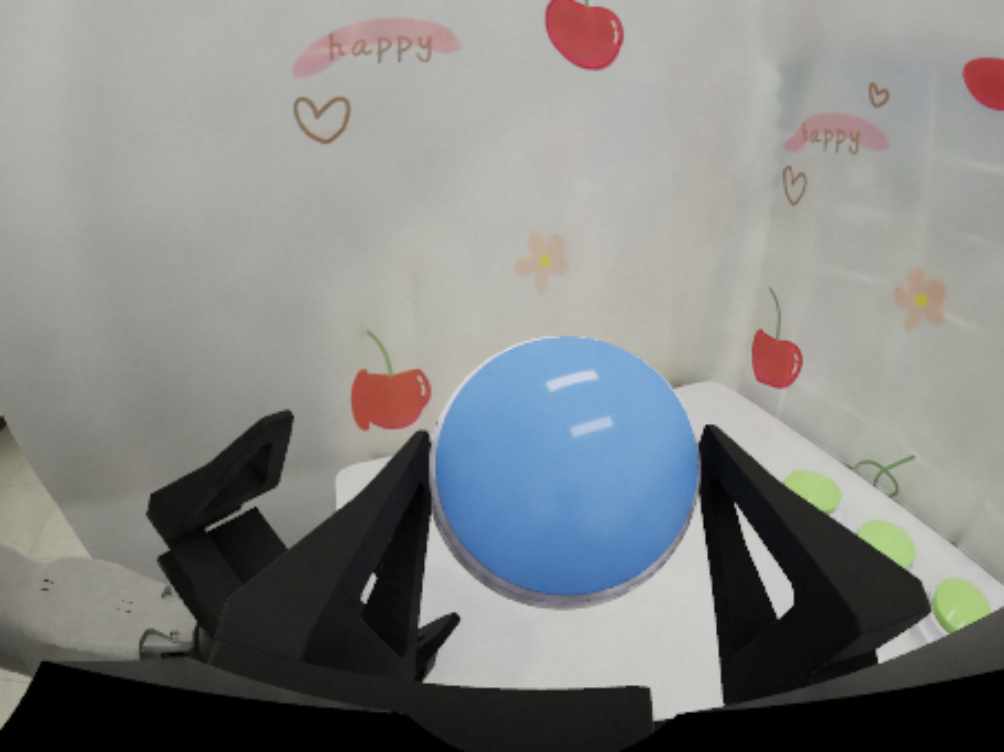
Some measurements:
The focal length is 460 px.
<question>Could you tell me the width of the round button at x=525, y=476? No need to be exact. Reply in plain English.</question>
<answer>The estimated width of the round button at x=525, y=476 is 0.07 m.</answer>
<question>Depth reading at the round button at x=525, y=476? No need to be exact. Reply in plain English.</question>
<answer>Measured from the camera, the round button at x=525, y=476 is 0.11 m away.</answer>
